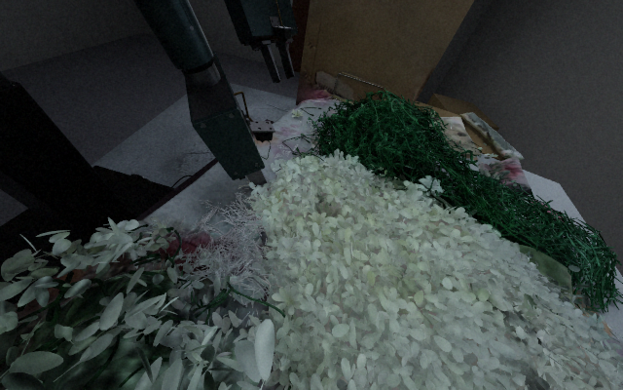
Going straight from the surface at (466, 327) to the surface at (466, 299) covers 2 cm.
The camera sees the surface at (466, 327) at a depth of 18 cm.
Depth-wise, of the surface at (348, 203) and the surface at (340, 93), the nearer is the surface at (348, 203).
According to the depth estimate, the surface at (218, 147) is 20 cm from the camera.
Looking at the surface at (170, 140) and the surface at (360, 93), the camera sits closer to the surface at (360, 93).
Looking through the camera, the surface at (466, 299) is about 19 cm away.
